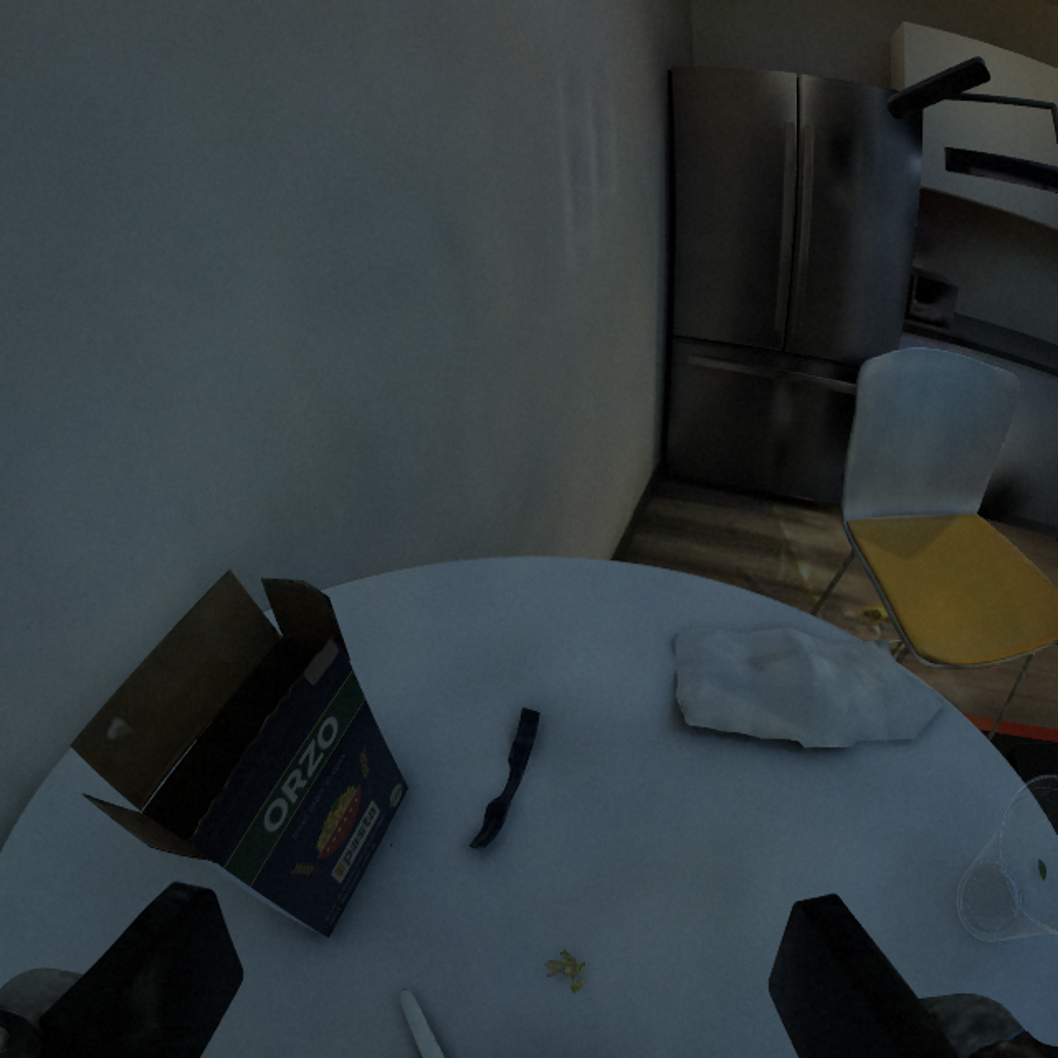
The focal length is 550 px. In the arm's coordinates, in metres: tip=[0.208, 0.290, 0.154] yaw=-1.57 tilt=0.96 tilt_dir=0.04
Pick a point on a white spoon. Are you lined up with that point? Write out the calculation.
White spoon: at (410, 1010)
Going straight down, the gripper lands at: (544, 1001)
Error right in the picture: about -0.066 m
Error up in the picture: about -0.009 m
Picture right, in the arm's axes = (cos(yaw), sin(yaw)) = (cos(-1.57), sin(-1.57)) = (0.001, -1.000)
Picture up, in the arm's axes = (-sin(yaw), cos(yaw)) = (1.000, 0.001)
Move = error right * picture right + error up * picture up = -0.066 * (0.001, -1.000) + (-0.009) * (1.000, 0.001) = (-0.009, 0.066) m
New position = tip + move = (0.208, 0.290) + (-0.009, 0.066) = (0.199, 0.356) m
Length of the move = sqrt((-0.009)^2 + 0.066^2) = 0.067 m
Lined up (within 0.02 m)? 0.067 >= 0.02, so no
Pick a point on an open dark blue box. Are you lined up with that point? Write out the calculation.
Open dark blue box: at (316, 754)
Going straight down, the gripper lands at: (544, 1001)
Error right in the picture: about -0.093 m
Error up in the picture: about 0.090 m
Picture right, in the arm's axes = (cos(yaw), sin(yaw)) = (cos(-1.57), sin(-1.57)) = (0.001, -1.000)
Picture up, in the arm's axes = (-sin(yaw), cos(yaw)) = (1.000, 0.001)
Move = error right * picture right + error up * picture up = -0.093 * (0.001, -1.000) + 0.090 * (1.000, 0.001) = (0.090, 0.093) m
New position = tip + move = (0.208, 0.290) + (0.090, 0.093) = (0.298, 0.383) m
Length of the move = sqrt(0.090^2 + 0.093^2) = 0.129 m
Lined up (within 0.02 m)? 0.129 >= 0.02, so no
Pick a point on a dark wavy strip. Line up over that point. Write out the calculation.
Dark wavy strip: at (521, 756)
Going straight down, the gripper lands at: (544, 1001)
Error right in the picture: about -0.012 m
Error up in the picture: about 0.151 m
Picture right, in the arm's axes = (cos(yaw), sin(yaw)) = (cos(-1.57), sin(-1.57)) = (0.001, -1.000)
Picture up, in the arm's axes = (-sin(yaw), cos(yaw)) = (1.000, 0.001)
Move = error right * picture right + error up * picture up = -0.012 * (0.001, -1.000) + 0.151 * (1.000, 0.001) = (0.151, 0.012) m
New position = tip + move = (0.208, 0.290) + (0.151, 0.012) = (0.359, 0.302) m
Length of the move = sqrt(0.151^2 + 0.012^2) = 0.151 m
Already lined up (within 0.02 m)? 0.151 >= 0.02, so no
